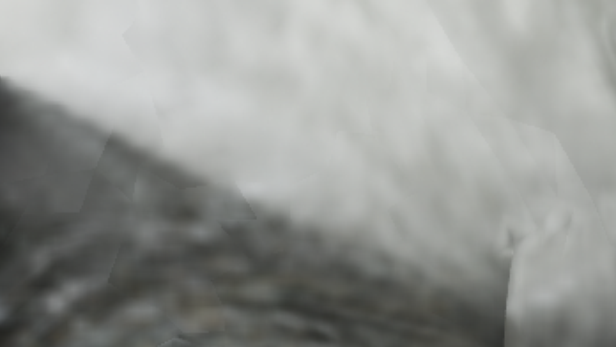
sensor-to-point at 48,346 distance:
6.0 centimetres.
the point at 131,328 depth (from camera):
6.3 centimetres.
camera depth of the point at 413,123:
6.1 centimetres.
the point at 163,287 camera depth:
6.3 centimetres.
